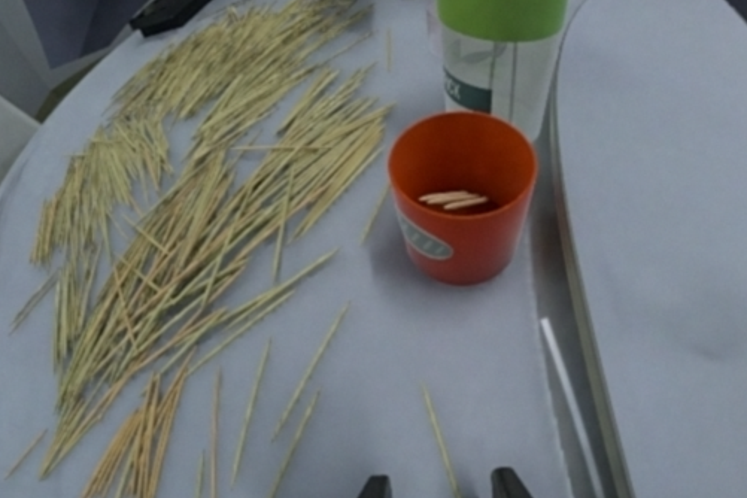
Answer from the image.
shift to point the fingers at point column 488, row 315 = right 1.9 centimeters / up 1.7 centimeters
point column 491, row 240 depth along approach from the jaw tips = 4.9 centimeters
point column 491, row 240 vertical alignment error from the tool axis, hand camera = up 4.9 centimeters
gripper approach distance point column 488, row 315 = 6.1 centimeters
